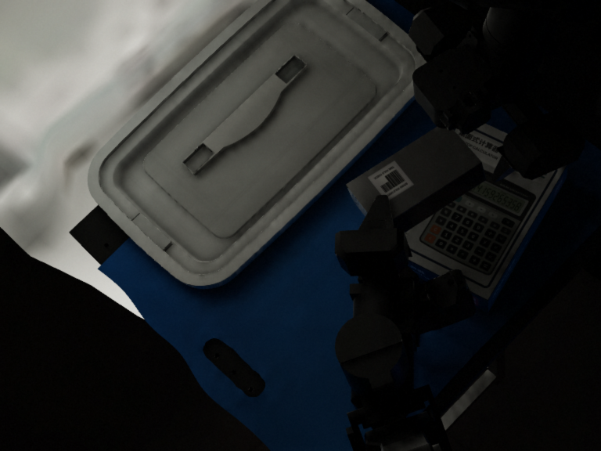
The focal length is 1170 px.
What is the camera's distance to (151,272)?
1.305 meters

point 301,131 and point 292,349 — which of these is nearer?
point 292,349

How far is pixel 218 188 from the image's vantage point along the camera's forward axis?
132.6cm

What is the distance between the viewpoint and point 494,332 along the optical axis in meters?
1.217

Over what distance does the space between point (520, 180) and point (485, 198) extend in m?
0.041

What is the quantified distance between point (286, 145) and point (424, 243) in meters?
0.212

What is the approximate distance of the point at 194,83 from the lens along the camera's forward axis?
54.04 inches

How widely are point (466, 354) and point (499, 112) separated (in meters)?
0.282

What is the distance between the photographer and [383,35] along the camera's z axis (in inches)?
53.32

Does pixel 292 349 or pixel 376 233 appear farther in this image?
pixel 292 349

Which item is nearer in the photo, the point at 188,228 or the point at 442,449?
the point at 442,449

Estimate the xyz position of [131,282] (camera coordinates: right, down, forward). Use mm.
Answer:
(-187, 63, 1304)

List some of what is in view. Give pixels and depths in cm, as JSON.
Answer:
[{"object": "white tray", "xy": [278, 133], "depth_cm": 134.1}, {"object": "small box", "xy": [420, 174], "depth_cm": 114.0}]

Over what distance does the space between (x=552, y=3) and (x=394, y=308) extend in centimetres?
33.2

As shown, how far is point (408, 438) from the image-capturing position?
96.5cm

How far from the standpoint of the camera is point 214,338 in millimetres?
1264

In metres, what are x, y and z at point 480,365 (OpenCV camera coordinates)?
(0.185, 0.144, 1.208)

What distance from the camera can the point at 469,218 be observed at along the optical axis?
48.35 inches
